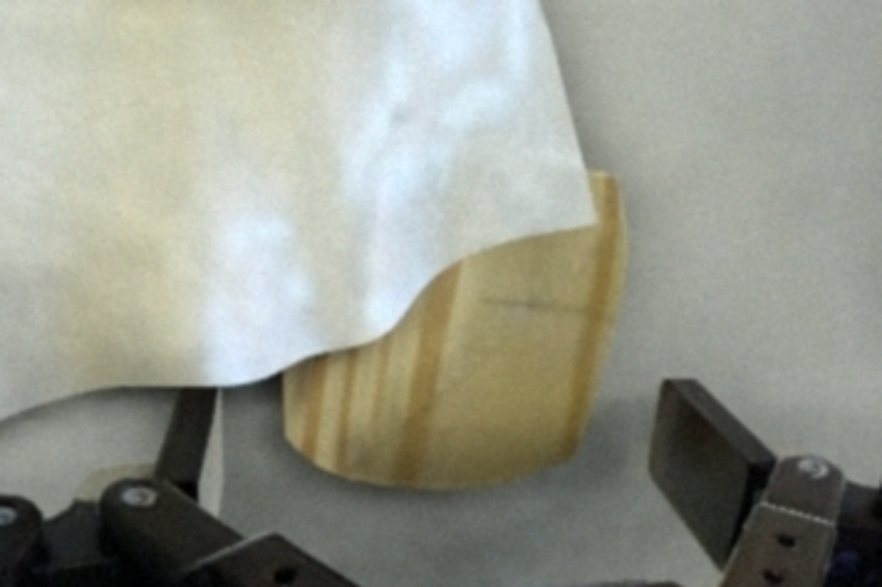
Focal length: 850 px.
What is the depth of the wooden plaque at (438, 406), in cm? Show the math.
Actual size ≈ 6.7 cm
Endpoints: (335, 475), (624, 284)
Apparent size = √((624 - 335)² + (475 - 284)²) = 346 px
Depth = focal length · actual size / apparent size = 850 · 6.7 / 346 = 16.5 cm
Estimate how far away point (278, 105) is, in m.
0.140
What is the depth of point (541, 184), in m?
0.150
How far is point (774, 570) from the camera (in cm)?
8.3
